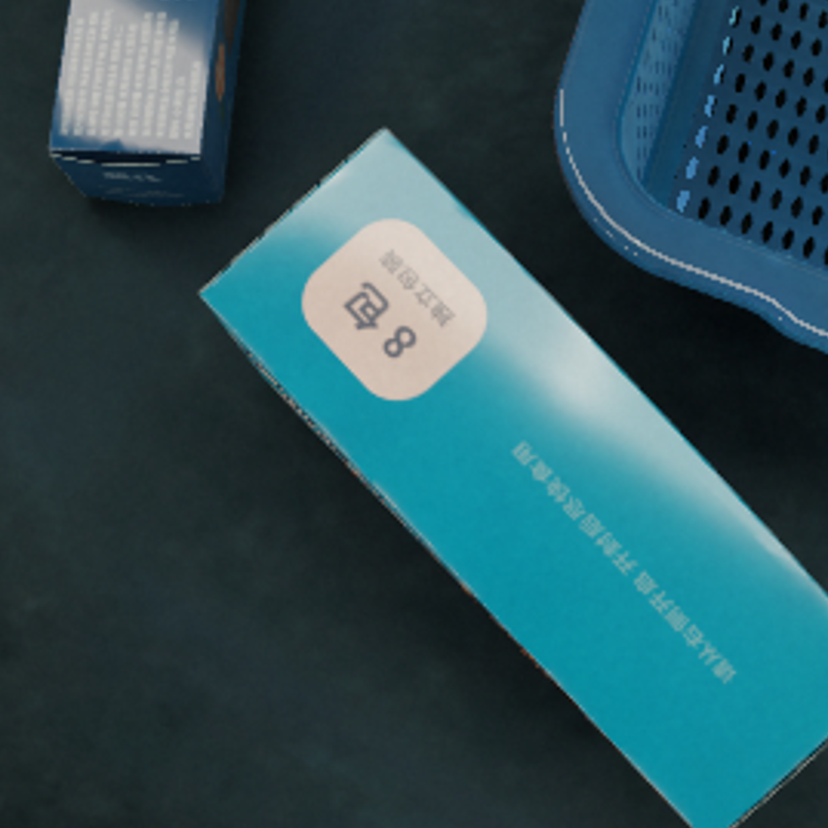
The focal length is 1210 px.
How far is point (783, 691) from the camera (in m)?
0.242
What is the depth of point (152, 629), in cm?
37.6
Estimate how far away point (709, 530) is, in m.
0.244
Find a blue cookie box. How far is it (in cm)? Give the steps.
Location: (614, 500)
Edges: (286, 209), (809, 759)
Size in the image = √((809 - 286)² + (759 - 209)²) = 759 px
Real size ≈ 16.0 cm
Depth = focal length × real size / size in the image = 1210 × 16.0 / 759 = 25.5 cm
